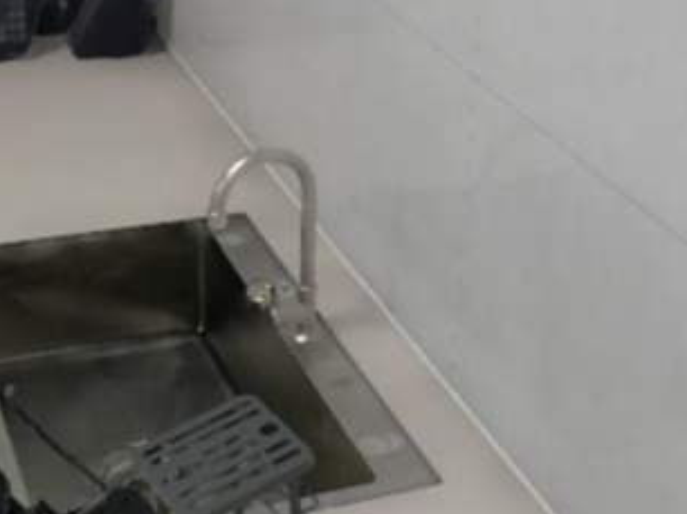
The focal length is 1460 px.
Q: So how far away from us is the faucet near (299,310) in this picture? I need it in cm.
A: 184 cm
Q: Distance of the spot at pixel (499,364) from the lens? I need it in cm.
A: 163 cm
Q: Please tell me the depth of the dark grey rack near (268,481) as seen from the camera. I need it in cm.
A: 123 cm
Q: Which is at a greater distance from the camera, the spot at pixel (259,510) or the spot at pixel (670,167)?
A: the spot at pixel (259,510)
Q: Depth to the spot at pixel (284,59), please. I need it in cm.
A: 219 cm
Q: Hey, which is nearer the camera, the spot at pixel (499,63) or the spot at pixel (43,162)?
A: the spot at pixel (499,63)
